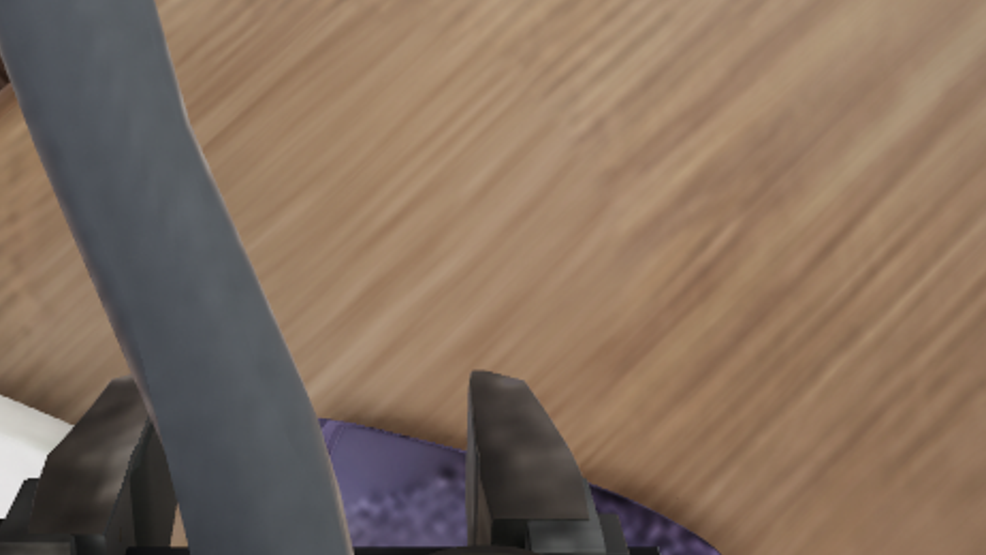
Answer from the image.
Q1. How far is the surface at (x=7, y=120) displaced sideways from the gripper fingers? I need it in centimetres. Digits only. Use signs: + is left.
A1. 7.7

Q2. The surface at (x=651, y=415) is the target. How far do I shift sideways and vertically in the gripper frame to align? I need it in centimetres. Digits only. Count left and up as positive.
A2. (-7.5, -4.0)

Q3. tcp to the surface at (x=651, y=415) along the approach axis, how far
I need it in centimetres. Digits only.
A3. 6.9

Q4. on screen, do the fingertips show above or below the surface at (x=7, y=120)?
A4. Below

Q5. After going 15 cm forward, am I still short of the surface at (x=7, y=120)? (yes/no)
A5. No

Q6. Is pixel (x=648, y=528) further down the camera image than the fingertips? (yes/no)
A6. Yes

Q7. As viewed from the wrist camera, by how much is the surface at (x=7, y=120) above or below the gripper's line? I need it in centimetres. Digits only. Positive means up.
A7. 2.6

